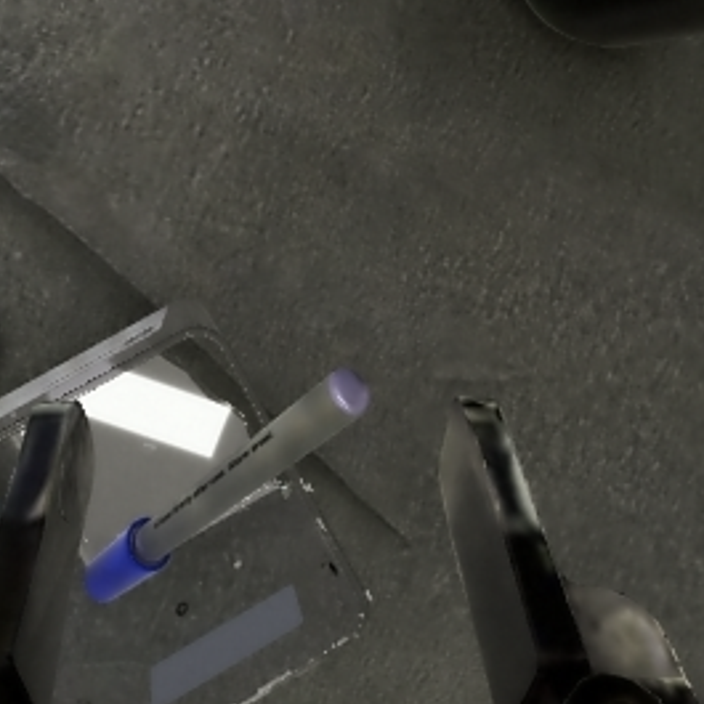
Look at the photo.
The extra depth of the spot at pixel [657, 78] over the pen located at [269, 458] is 9.3 cm.
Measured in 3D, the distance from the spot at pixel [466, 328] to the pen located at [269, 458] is 12.9 cm.
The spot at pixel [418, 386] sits 29.7 cm from the camera.
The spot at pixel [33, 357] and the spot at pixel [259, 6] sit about 15.5 cm from each other.
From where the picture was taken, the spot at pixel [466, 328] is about 29.4 cm away.
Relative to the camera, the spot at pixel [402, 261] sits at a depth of 28.1 cm.
